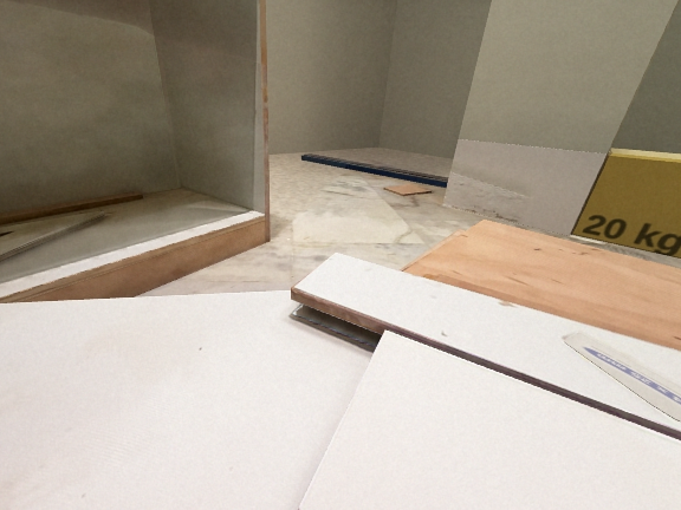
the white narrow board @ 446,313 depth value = 0.363 m
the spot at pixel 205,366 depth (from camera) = 0.305 m
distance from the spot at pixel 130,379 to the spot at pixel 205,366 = 0.071 m
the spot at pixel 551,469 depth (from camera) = 0.227 m
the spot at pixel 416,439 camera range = 0.236 m
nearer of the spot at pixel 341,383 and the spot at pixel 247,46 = The spot at pixel 341,383
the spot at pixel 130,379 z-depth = 0.280 m
